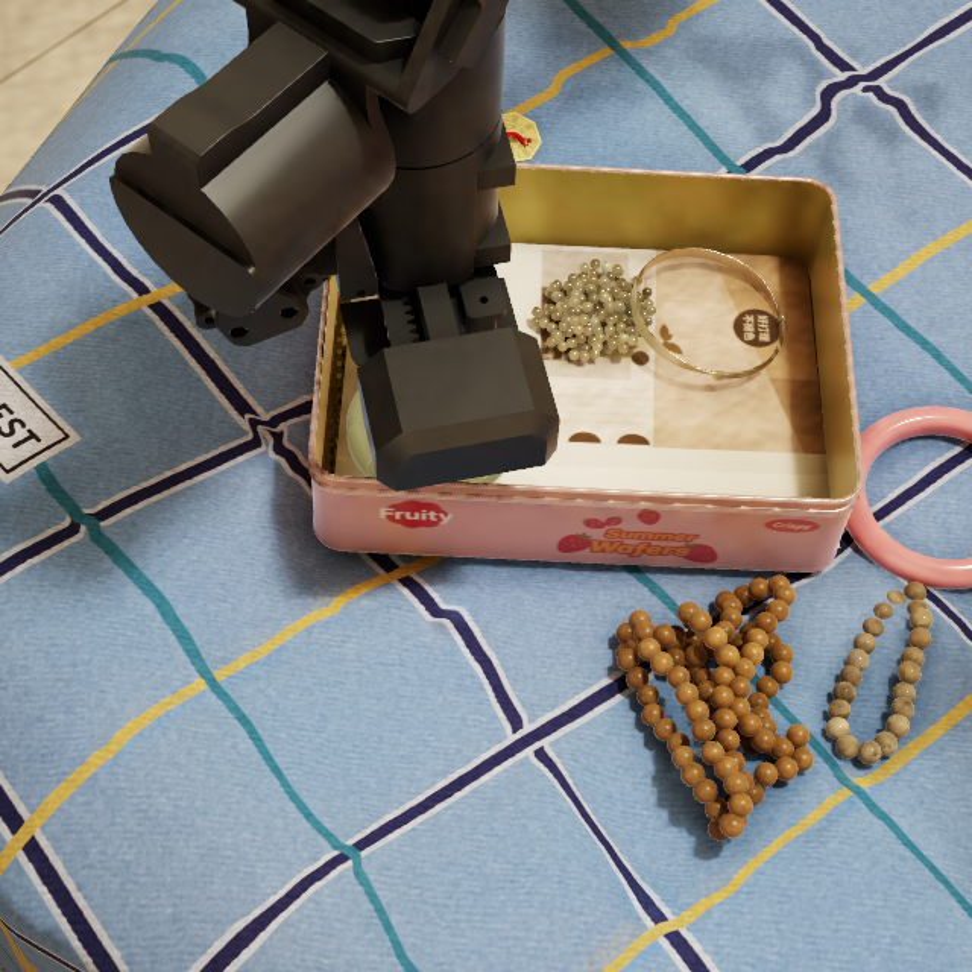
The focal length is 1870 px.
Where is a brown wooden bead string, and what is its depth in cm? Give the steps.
Location: (728, 690)
Opposite edges: (701, 610), (753, 806)
Span in pixels = sqrt((753 - 701)**2 + (806 - 610)**2) = 203 px
Physical span ~ 7.0 cm
Distance from the camera = focal length * physical span / span in pixels = 1870 * 7.0 / 203 = 64.5 cm
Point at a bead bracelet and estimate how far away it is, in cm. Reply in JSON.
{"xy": [895, 597], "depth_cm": 69.4}
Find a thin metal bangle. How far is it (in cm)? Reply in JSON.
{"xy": [767, 362], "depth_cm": 74.4}
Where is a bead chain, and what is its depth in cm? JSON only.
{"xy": [612, 298], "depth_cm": 75.2}
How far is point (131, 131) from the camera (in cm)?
80.1
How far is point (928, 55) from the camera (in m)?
0.836
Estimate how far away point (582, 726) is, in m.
0.662
